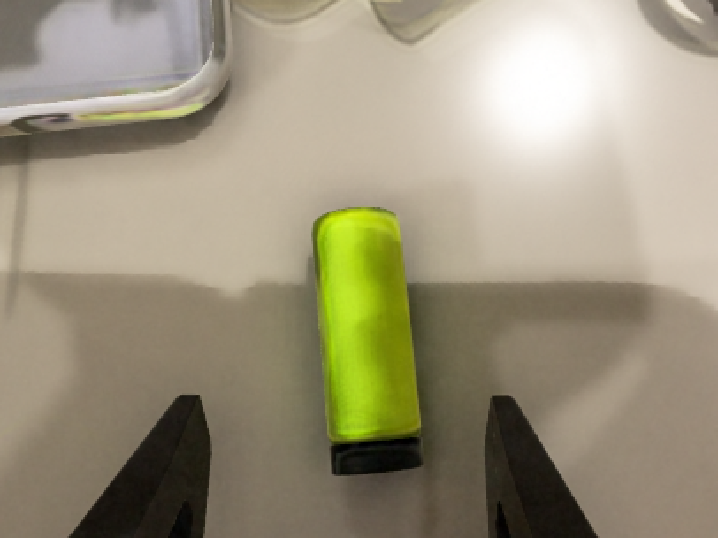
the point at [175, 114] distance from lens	16.7 cm
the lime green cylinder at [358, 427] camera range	14.2 cm
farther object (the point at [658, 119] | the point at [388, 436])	the point at [658, 119]
